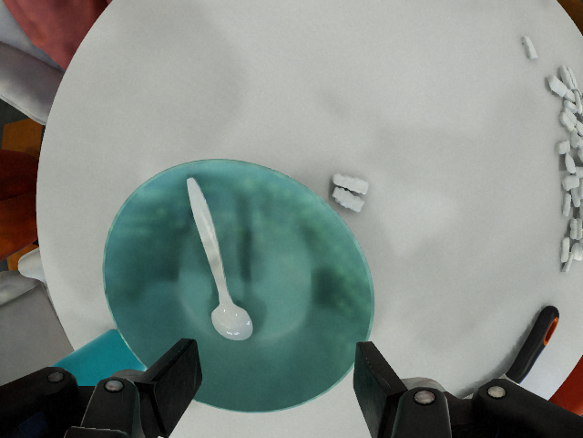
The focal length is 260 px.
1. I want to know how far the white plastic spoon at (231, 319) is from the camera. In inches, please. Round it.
7 in.
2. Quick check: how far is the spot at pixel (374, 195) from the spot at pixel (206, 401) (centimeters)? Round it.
20 cm.
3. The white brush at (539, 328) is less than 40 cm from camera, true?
Yes.
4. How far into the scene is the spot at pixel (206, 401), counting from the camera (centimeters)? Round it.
15 cm.
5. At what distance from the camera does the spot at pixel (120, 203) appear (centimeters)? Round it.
20 cm.
